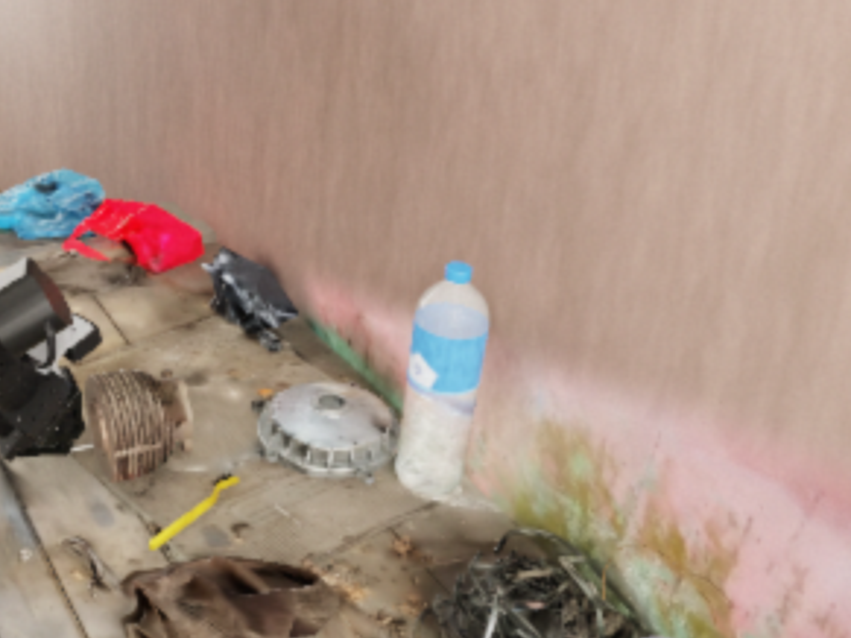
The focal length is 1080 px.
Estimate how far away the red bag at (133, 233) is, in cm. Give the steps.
Real size ~ 22.5 cm
Edges: (85, 221), (204, 252)
Apparent size = sqrt((204 - 85)**2 + (252 - 221)**2) = 123 px
Depth = focal length * real size / apparent size = 1080 * 22.5 / 123 = 197.6 cm
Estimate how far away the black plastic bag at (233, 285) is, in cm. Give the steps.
Real size ~ 15.7 cm
Edges: (203, 263), (283, 321)
Apparent size = sqrt((283 - 203)**2 + (321 - 263)**2) = 99 px
Depth = focal length * real size / apparent size = 1080 * 15.7 / 99 = 171.3 cm
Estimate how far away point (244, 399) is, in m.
1.528
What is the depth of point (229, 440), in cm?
144.4
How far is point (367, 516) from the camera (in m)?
1.320
